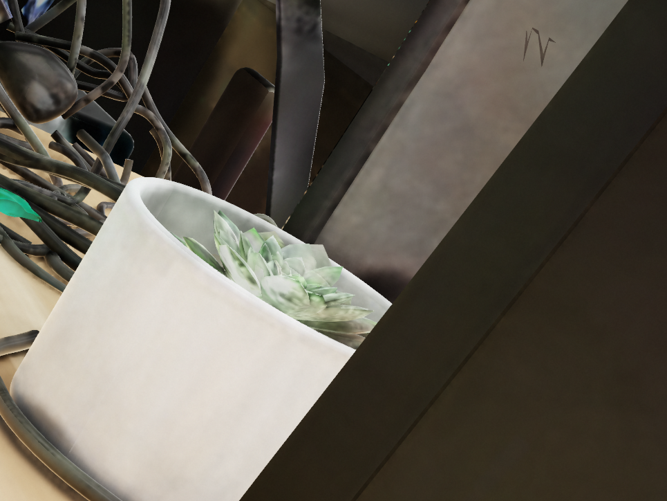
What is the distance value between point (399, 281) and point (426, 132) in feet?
0.120

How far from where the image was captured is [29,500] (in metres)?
0.424

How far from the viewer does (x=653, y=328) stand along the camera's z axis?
0.712 feet

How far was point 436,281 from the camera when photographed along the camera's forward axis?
23.1 cm

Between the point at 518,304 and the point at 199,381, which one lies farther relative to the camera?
the point at 199,381

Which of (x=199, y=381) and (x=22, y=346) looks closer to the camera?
(x=199, y=381)

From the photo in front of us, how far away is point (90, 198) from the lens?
0.683 m

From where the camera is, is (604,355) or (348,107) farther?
(348,107)

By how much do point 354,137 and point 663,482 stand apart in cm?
30.3

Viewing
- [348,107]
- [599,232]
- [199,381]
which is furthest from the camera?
[348,107]

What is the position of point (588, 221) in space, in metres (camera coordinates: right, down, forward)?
(0.026, -0.003, 0.220)

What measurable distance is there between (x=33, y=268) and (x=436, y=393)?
0.352m

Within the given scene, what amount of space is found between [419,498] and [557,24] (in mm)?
293

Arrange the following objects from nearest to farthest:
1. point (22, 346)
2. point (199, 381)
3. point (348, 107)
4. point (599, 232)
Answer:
point (599, 232) < point (199, 381) < point (22, 346) < point (348, 107)

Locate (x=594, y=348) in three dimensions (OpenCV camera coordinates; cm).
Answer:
(2.7, 1.0, 22.0)

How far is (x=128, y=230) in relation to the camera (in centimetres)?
44.5

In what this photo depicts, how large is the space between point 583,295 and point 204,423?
221mm

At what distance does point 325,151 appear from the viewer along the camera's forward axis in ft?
4.641

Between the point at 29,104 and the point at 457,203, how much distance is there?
22.0 centimetres

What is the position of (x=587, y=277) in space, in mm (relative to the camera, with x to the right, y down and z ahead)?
(26, 3, 220)

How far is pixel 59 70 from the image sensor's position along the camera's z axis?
0.692 m

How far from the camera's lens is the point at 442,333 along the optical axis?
0.750 feet

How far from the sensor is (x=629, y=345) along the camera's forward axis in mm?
218
